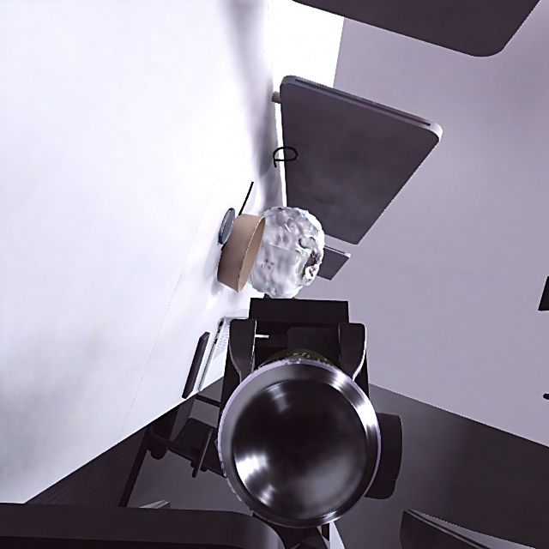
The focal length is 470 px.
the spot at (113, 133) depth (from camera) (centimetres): 39
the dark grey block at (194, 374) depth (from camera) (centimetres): 108
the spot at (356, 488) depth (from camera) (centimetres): 16
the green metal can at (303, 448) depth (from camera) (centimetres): 17
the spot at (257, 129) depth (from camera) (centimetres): 93
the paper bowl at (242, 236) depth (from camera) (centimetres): 98
